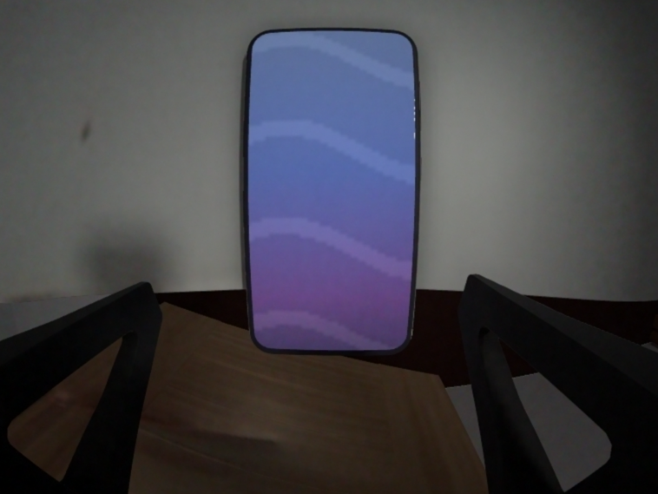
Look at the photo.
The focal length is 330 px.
Prompt: Compare the surface at 140,308 with the surface at 266,119: which one is closer to the camera?
Response: the surface at 140,308

Prompt: Compare the surface at 319,55 with the surface at 596,343: which one is closer to the camera?
Response: the surface at 596,343

Prompt: Work out how far the surface at 298,87 is from the camera's viewpoint. (Unit: inches)
Response: 4.6 in

Prompt: Depth of the phone seen at 350,119 from the viewer (inches)?
Response: 4.7 in

Prompt: distance from camera to the surface at 408,328 (inches)?
Response: 5.2 in

Prompt: For this image, is the surface at 261,109 less than 2.2 in away from the camera? (yes/no)
Response: no

Prompt: Distance, the surface at 140,308 to the phone seen at 350,119 (inches)?
Response: 3.8 in

